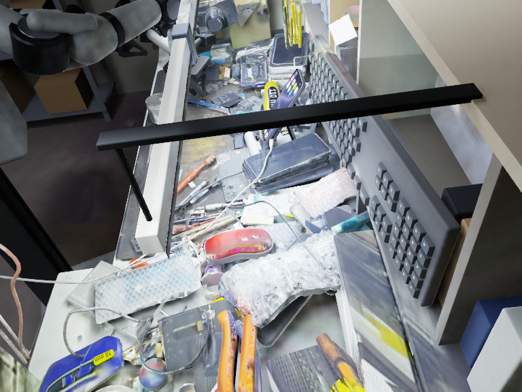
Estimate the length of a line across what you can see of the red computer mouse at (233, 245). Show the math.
Actual size ≈ 11.8 cm
Opposite edges: (203, 250), (273, 239)
Size in the image = √((273 - 203)² + (250 - 239)²) = 71 px
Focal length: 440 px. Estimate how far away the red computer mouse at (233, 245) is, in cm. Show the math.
Depth = focal length · actual size / size in the image = 440 · 11.8 / 71 = 73.1 cm
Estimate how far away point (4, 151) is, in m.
1.062
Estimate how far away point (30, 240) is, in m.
1.295
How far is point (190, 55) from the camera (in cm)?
68.4
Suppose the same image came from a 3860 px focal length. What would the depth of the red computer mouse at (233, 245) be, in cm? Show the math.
Depth = focal length · actual size / size in the image = 3860 · 11.8 / 71 = 641.5 cm
